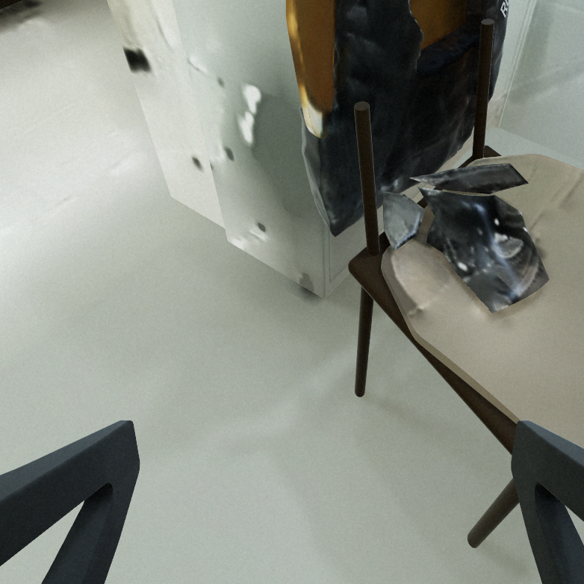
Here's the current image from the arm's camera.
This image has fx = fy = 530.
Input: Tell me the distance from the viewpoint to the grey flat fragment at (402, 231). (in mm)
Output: roughly 781 mm
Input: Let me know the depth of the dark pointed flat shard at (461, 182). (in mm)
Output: roughly 768 mm
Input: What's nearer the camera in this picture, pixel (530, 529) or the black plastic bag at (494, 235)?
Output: pixel (530, 529)
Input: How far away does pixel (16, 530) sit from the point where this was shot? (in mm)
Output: roughly 87 mm
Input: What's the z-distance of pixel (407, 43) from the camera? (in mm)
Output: roughly 738 mm
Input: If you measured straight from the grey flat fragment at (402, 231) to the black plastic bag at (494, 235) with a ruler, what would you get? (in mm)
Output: roughly 134 mm
